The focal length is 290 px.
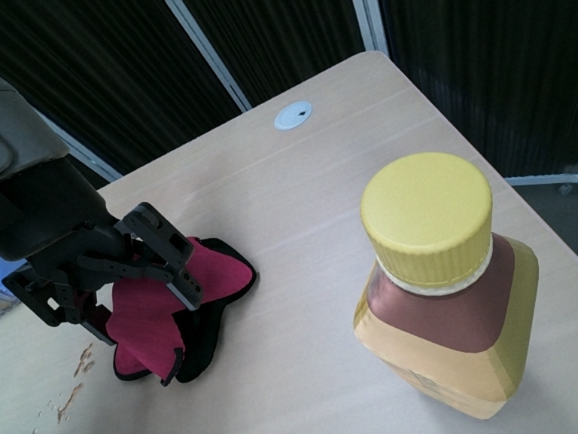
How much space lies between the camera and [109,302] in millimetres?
464

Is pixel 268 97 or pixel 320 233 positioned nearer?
pixel 320 233

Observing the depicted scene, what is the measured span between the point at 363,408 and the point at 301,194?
25.8 cm

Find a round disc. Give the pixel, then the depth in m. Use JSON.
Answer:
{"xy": [298, 110], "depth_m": 0.530}

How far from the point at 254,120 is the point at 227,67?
16.10 inches

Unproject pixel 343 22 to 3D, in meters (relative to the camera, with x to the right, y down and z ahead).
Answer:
(0.116, -0.400, 0.595)

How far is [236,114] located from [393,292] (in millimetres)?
1037

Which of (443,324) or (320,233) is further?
(320,233)

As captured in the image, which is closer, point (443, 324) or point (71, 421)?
point (443, 324)

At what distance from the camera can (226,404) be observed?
0.29 metres

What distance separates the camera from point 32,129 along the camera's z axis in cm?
22.6

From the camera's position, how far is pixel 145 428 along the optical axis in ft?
1.04

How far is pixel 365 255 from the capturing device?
1.000ft

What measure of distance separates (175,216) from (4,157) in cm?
31.1

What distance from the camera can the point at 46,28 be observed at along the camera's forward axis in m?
0.80

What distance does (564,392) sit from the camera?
0.18 m

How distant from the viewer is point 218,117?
1.03 m

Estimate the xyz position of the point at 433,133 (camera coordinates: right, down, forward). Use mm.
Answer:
(185, -106, 355)
